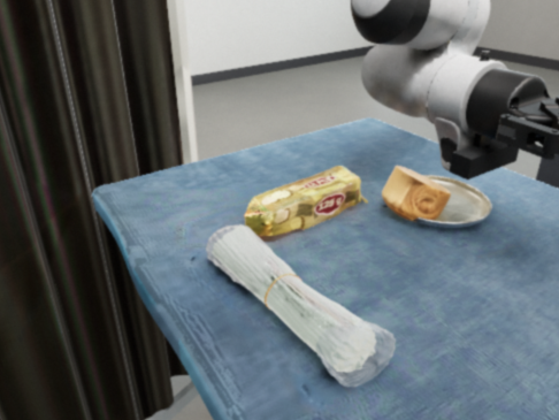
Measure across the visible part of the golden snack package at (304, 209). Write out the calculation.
Physical size ≈ 6.4 cm
Endpoints: (295, 181), (311, 226)
Size in pixels = √((311 − 295)² + (226 − 181)²) = 48 px
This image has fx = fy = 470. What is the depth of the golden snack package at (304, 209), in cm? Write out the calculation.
Depth = focal length × physical size / size in pixels = 470 × 6.4 / 48 = 62.7 cm
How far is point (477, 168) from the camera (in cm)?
53.3
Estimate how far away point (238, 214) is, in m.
0.647
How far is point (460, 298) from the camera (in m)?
0.483
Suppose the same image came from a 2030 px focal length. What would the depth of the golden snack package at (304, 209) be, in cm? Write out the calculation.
Depth = focal length × physical size / size in pixels = 2030 × 6.4 / 48 = 270.7 cm
